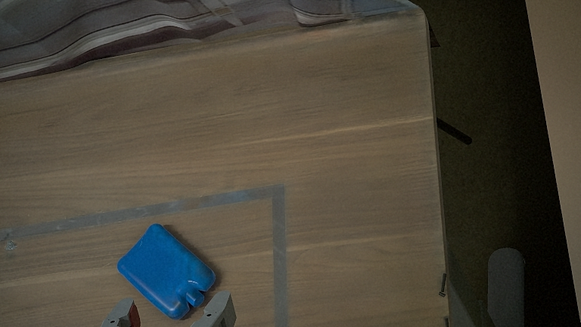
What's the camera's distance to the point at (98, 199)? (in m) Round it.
Close to 1.9 m.
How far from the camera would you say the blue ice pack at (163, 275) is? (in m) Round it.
1.7 m from the camera.
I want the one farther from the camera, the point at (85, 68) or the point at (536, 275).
That would be the point at (536, 275).
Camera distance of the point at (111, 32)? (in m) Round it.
About 1.9 m.
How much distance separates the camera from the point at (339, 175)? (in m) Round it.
It's roughly 1.8 m from the lens.
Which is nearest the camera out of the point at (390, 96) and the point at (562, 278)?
The point at (390, 96), it seems.
